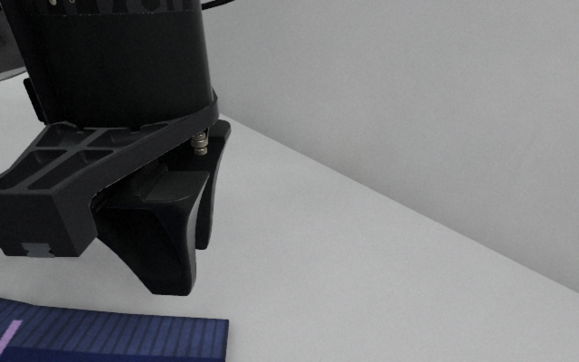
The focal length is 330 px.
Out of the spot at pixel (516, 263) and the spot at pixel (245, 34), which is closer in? spot at pixel (516, 263)
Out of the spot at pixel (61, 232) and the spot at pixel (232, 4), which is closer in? spot at pixel (61, 232)
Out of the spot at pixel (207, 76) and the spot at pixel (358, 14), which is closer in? spot at pixel (207, 76)
